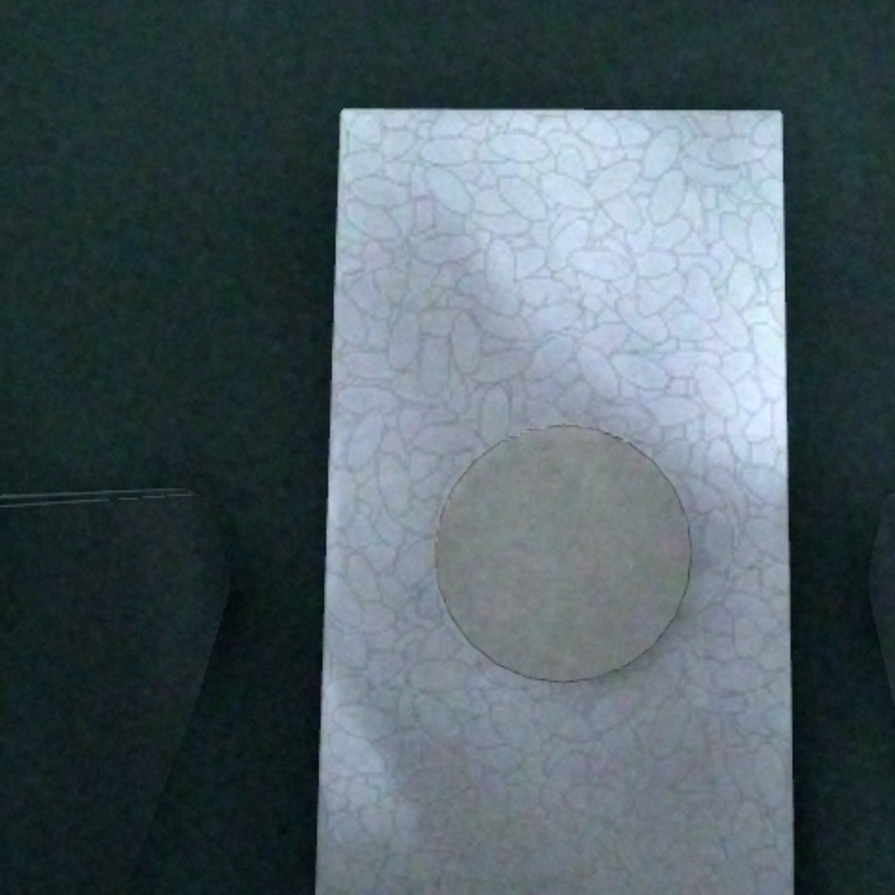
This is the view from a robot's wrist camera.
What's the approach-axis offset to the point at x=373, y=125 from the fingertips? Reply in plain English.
0.011 m.

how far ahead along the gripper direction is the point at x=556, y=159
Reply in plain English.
It's 0.009 m.

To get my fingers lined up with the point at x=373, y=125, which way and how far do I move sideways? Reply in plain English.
Around 0.013 m left.

